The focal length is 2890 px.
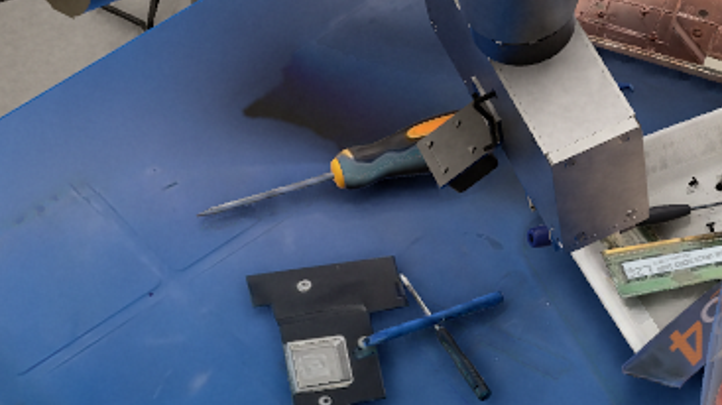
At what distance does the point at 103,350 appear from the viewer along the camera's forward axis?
138.7 cm

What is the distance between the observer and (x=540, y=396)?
1.379m

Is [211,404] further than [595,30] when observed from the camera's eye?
No

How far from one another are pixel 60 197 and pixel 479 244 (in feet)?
0.687

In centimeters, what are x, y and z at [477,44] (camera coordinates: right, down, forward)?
(5.0, -6.8, 124.9)

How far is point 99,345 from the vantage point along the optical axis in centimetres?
138.9

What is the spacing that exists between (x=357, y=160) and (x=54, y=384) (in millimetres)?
188

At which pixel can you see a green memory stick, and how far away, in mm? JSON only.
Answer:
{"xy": [707, 248], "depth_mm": 1422}

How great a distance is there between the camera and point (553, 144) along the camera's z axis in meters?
1.219

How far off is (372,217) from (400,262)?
0.030 metres

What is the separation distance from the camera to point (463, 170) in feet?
4.263

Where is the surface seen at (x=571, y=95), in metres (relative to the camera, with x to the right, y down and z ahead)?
(0.090, -0.046, 1.231)

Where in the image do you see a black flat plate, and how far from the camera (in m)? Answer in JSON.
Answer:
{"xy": [311, 323], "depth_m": 1.393}

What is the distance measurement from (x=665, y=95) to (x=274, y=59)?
20.3 cm

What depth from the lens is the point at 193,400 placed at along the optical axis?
1.372m

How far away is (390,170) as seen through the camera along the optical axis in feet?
4.717

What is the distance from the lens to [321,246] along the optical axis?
1.427m

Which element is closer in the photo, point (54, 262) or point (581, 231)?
point (581, 231)

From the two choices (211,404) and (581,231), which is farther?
(211,404)
